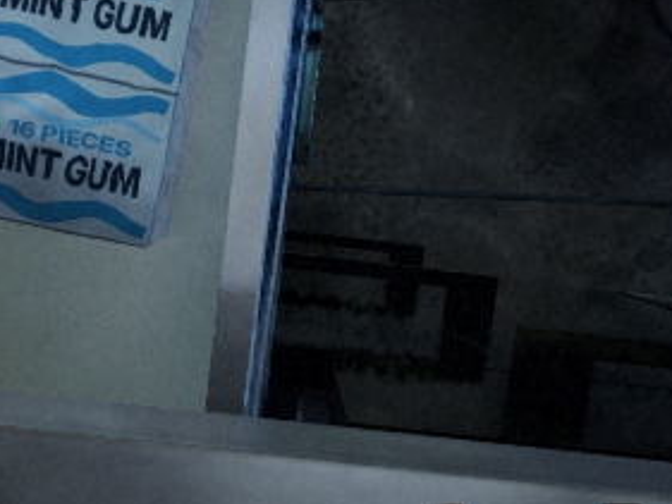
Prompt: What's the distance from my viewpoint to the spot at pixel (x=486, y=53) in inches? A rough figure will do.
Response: The camera sees the spot at pixel (x=486, y=53) at a depth of 44 inches.

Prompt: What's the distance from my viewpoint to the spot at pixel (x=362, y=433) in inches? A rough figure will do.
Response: The camera sees the spot at pixel (x=362, y=433) at a depth of 12 inches.

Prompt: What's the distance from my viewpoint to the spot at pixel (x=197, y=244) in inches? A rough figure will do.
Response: The camera sees the spot at pixel (x=197, y=244) at a depth of 16 inches.

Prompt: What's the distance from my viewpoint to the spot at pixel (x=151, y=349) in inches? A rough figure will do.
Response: The camera sees the spot at pixel (x=151, y=349) at a depth of 16 inches.

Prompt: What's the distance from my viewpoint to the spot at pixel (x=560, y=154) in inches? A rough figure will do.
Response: The camera sees the spot at pixel (x=560, y=154) at a depth of 44 inches.

